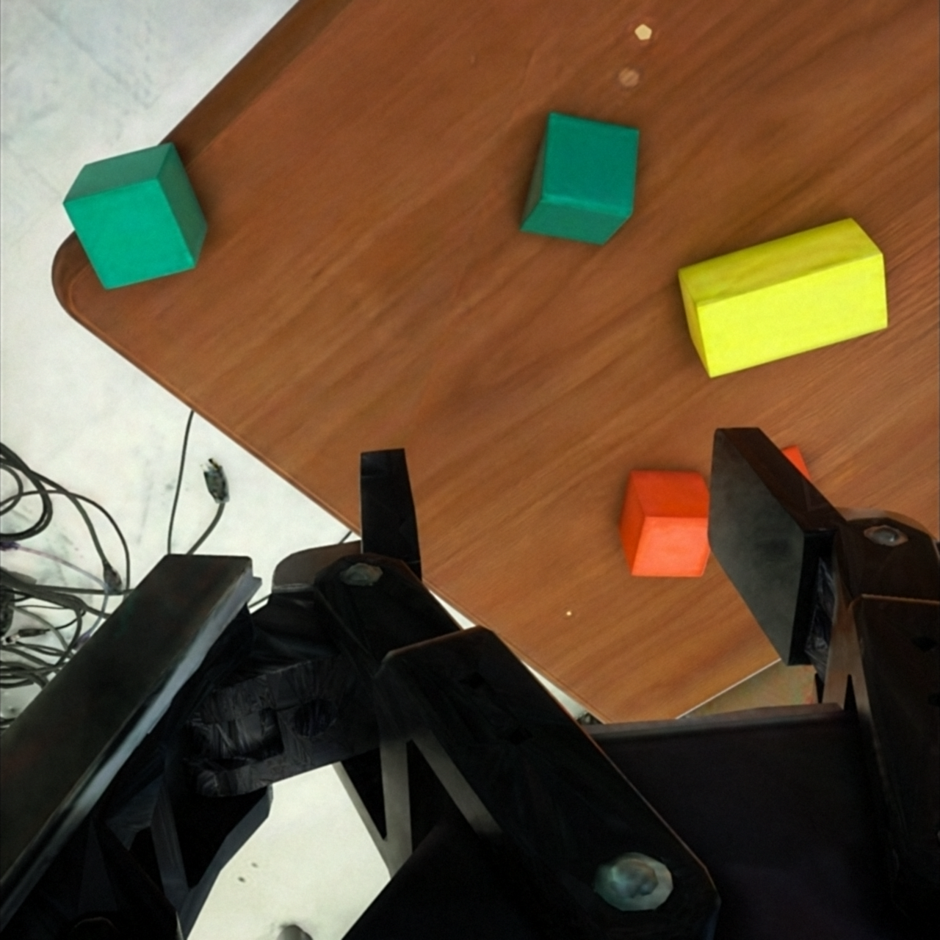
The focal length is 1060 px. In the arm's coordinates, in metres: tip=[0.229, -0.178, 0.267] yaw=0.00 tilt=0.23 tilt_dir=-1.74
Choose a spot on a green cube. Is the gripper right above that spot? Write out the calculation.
Green cube: pixel (107, 209)
Spot straight below the gripper: (472, 104)
Gap right in the picture: about -0.108 m
Gap up in the picture: about -0.018 m
Picture right, in the arm's axes = (cos(yaw), sin(yaw)) = (cos(0.00), sin(0.00)) = (1.000, 0.000)
Picture up, in the arm's axes = (-sin(yaw), cos(yaw)) = (0.000, 1.000)
Move = gap right * picture right + gap up * picture up = -0.108 * (1.000, 0.000) + (-0.018) * (0.000, 1.000) = (-0.108, -0.018) m
Target = tip + move = (0.229, -0.178) + (-0.108, -0.018) = (0.121, -0.196) m
Length of the move = sqrt((-0.108)^2 + (-0.018)^2) = 0.109 m
Lined up (within 0.02 m)? 0.109 >= 0.02, so no
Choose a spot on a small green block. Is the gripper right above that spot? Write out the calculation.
Small green block: pixel (559, 196)
Spot straight below the gripper: (472, 104)
Gap right in the picture: about 0.025 m
Gap up in the picture: about -0.022 m
Picture right, in the arm's axes = (cos(yaw), sin(yaw)) = (cos(0.00), sin(0.00)) = (1.000, 0.000)
Picture up, in the arm's axes = (-sin(yaw), cos(yaw)) = (0.000, 1.000)
Move = gap right * picture right + gap up * picture up = 0.025 * (1.000, 0.000) + (-0.022) * (0.000, 1.000) = (0.025, -0.022) m
Target = tip + move = (0.229, -0.178) + (0.025, -0.022) = (0.254, -0.200) m
Length of the move = sqrt(0.025^2 + (-0.022)^2) = 0.033 m
Lined up (within 0.02 m)? 0.033 >= 0.02, so no
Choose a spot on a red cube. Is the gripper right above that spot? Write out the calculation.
Red cube: pixel (672, 513)
Spot straight below the gripper: (472, 104)
Gap right in the picture: about 0.072 m
Gap up in the picture: about -0.145 m
Picture right, in the arm's axes = (cos(yaw), sin(yaw)) = (cos(0.00), sin(0.00)) = (1.000, 0.000)
Picture up, in the arm's axes = (-sin(yaw), cos(yaw)) = (0.000, 1.000)
Move = gap right * picture right + gap up * picture up = 0.072 * (1.000, 0.000) + (-0.145) * (0.000, 1.000) = (0.072, -0.145) m
Target = tip + move = (0.229, -0.178) + (0.072, -0.145) = (0.301, -0.323) m
Length of the move = sqrt(0.072^2 + (-0.145)^2) = 0.162 m
Lined up (within 0.02 m)? 0.162 >= 0.02, so no
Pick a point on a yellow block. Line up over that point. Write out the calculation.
Yellow block: pixel (777, 307)
Spot straight below the gripper: (472, 104)
Gap right in the picture: about 0.096 m
Gap up in the picture: about -0.058 m
Picture right, in the arm's axes = (cos(yaw), sin(yaw)) = (cos(0.00), sin(0.00)) = (1.000, 0.000)
Picture up, in the arm's axes = (-sin(yaw), cos(yaw)) = (0.000, 1.000)
Move = gap right * picture right + gap up * picture up = 0.096 * (1.000, 0.000) + (-0.058) * (0.000, 1.000) = (0.096, -0.058) m
Target = tip + move = (0.229, -0.178) + (0.096, -0.058) = (0.325, -0.236) m
Length of the move = sqrt(0.096^2 + (-0.058)^2) = 0.112 m
Lined up before the move (within 0.02 m)? 0.112 >= 0.02, so no
